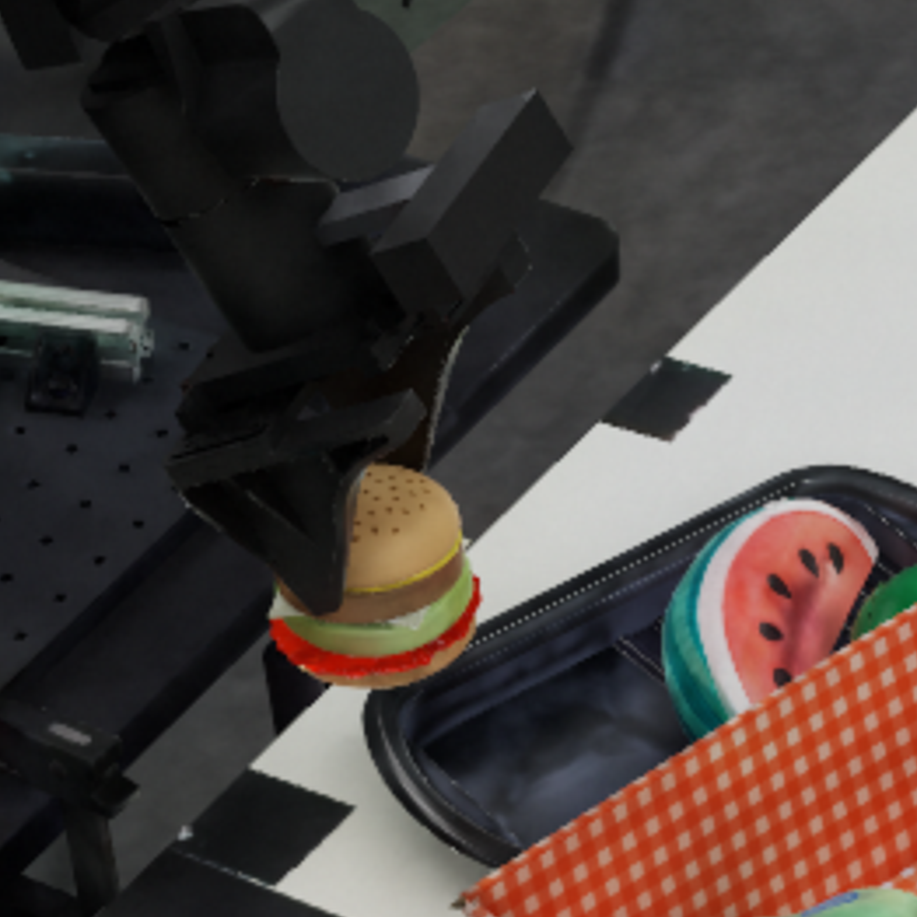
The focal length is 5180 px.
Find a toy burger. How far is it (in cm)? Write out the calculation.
Position in the image: (386, 596)
Endpoints: (318, 678), (456, 507)
Span in pixels = sqrt((456 - 318)**2 + (678 - 507)**2) = 220 px
Real span ~ 7.8 cm
Depth = focal length * real span / span in pixels = 5180 * 7.8 / 220 = 183.7 cm
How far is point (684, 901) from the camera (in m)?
1.812
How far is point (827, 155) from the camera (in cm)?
363.4
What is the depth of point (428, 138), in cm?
367.3
